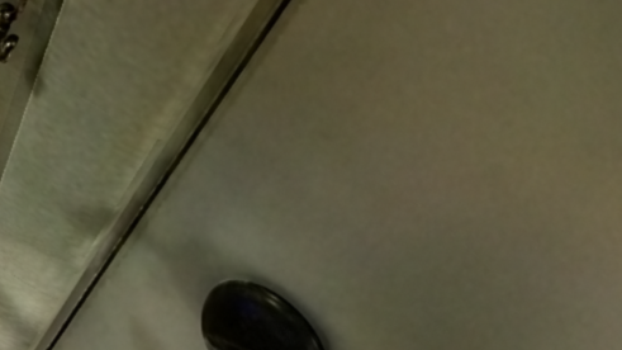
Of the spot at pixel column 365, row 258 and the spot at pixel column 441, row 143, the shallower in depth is the spot at pixel column 441, row 143.
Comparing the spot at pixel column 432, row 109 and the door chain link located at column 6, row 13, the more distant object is the door chain link located at column 6, row 13.
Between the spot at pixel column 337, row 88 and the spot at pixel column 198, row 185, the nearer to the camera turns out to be the spot at pixel column 337, row 88.
